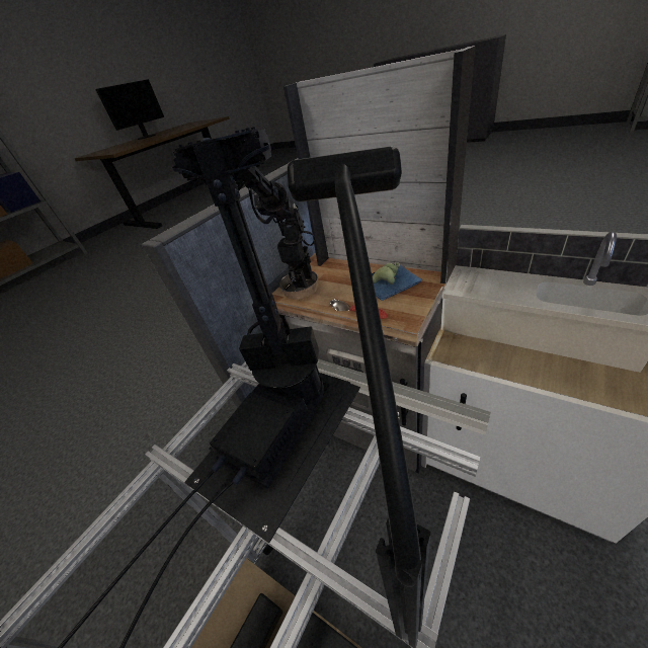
depth of pixel (158, 337)
Use cm. ~182.5 centimetres
Estimate how far from the lens pixel (578, 489) is. Use cm. ~71.8 centimetres
Work out how far pixel (246, 492) is from the camera's viewpoint. Use cm. ~43.8 centimetres
